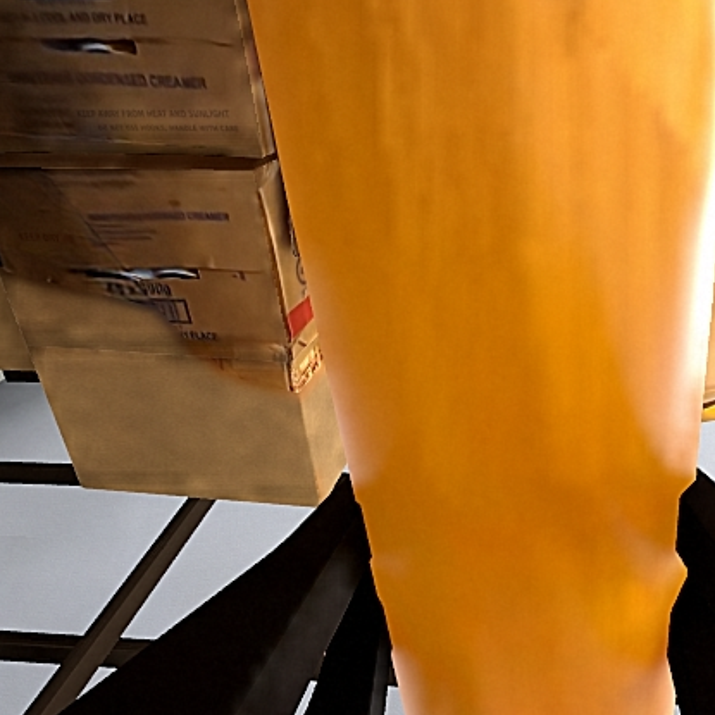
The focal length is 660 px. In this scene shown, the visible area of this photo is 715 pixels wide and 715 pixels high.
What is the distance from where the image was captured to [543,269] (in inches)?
2.21

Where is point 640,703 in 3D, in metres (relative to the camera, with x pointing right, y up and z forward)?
(0.044, -0.050, 0.096)

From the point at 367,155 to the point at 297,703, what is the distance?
0.054 m

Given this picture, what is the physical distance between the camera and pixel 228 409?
74.0 centimetres

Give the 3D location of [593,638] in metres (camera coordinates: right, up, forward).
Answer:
(0.032, -0.035, 0.084)

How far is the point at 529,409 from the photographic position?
0.065 metres

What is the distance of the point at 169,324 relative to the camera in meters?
0.687

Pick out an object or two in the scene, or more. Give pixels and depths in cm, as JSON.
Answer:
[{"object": "orange rod", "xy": [500, 66], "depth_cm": 4.8}]

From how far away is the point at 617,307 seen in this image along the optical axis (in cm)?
5.9

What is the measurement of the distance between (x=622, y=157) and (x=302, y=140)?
0.030 metres

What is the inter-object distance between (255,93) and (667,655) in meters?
0.548

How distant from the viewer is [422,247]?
0.058 m

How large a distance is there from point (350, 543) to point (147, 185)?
57.9 cm

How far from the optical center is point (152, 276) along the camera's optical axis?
0.665 meters

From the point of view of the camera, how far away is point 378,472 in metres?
0.082
